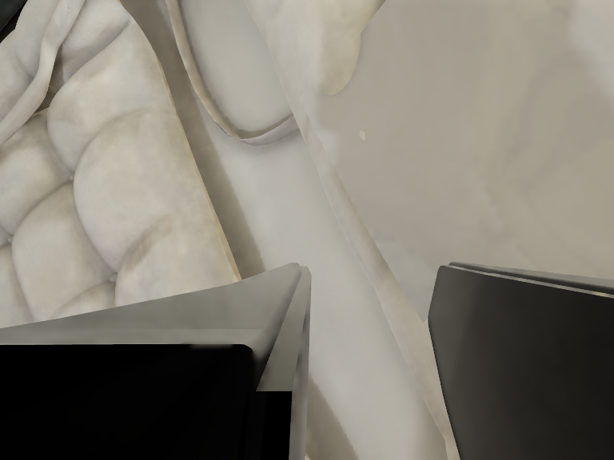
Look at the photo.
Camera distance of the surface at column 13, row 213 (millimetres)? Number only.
376
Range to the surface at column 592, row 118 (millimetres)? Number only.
193
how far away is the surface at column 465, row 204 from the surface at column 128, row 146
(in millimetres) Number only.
190
